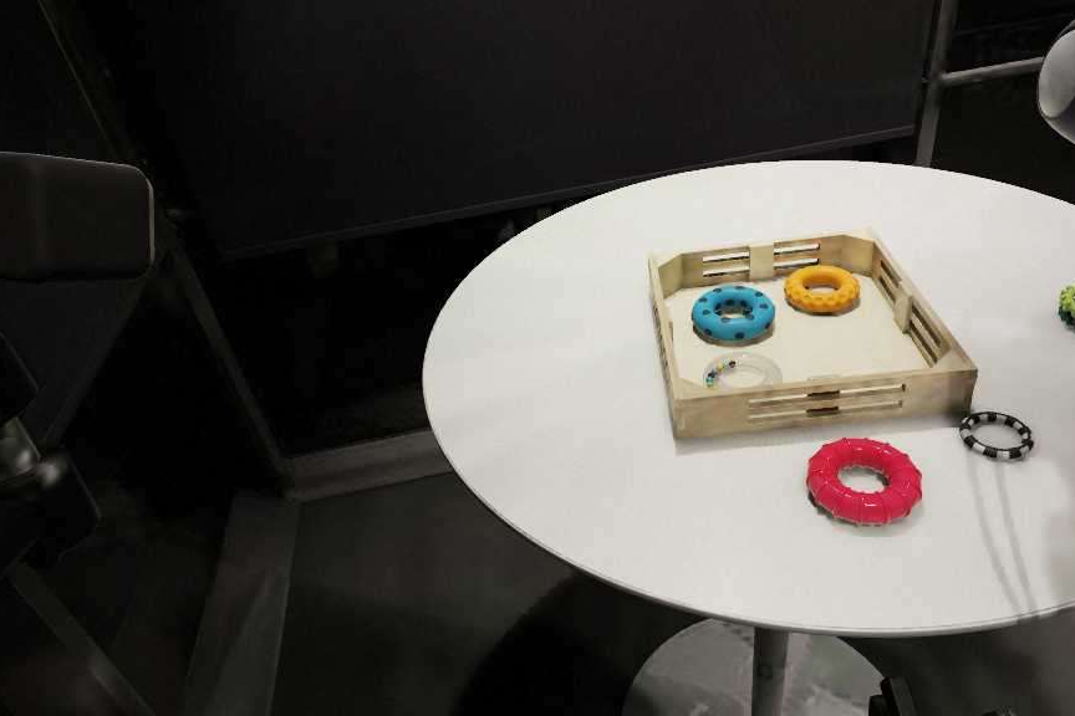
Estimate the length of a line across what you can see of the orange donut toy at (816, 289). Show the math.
Actual size: about 8.6 cm
Edge pixels: (784, 289), (859, 289)
Size in pixels = 859 - 784 = 75 px
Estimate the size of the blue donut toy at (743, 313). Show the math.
Actual size: about 9.7 cm
Edge pixels: (690, 313), (774, 313)
Size in pixels = 774 - 690 = 84 px
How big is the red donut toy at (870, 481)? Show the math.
Actual size: about 9.3 cm
Edge pixels: (806, 481), (920, 481)
Size in pixels = 920 - 806 = 114 px
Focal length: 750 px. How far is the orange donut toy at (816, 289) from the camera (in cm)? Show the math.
Distance = focal length * actual size / size in pixels = 750 * 8.6 / 75 = 86.0 cm
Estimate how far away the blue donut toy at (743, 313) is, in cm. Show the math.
Distance = focal length * actual size / size in pixels = 750 * 9.7 / 84 = 86.6 cm
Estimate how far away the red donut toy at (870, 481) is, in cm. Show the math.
Distance = focal length * actual size / size in pixels = 750 * 9.3 / 114 = 61.2 cm
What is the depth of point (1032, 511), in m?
0.62
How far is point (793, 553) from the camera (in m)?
0.62
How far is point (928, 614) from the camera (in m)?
0.56
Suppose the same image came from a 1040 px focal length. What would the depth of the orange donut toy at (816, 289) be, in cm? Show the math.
Distance = focal length * actual size / size in pixels = 1040 * 8.6 / 75 = 119.3 cm
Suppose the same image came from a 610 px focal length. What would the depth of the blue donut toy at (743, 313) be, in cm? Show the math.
Distance = focal length * actual size / size in pixels = 610 * 9.7 / 84 = 70.4 cm
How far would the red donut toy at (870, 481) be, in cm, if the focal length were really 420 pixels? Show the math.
Distance = focal length * actual size / size in pixels = 420 * 9.3 / 114 = 34.3 cm
